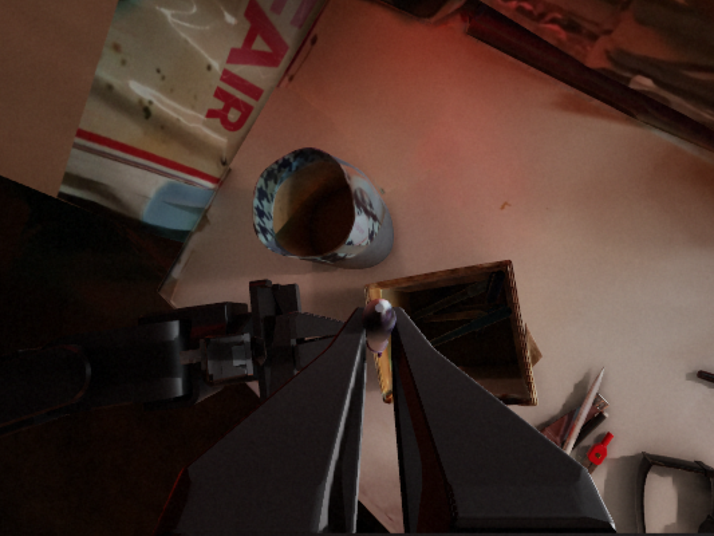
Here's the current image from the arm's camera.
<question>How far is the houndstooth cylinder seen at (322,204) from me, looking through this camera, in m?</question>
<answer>approx. 0.524m</answer>
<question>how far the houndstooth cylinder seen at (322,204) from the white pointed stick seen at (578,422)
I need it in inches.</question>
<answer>approx. 16.1in</answer>
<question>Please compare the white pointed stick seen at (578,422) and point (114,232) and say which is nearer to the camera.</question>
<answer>the white pointed stick seen at (578,422)</answer>
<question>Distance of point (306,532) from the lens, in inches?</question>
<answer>approx. 1.6in</answer>
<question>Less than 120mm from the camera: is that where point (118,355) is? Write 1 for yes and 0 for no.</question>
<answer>0</answer>
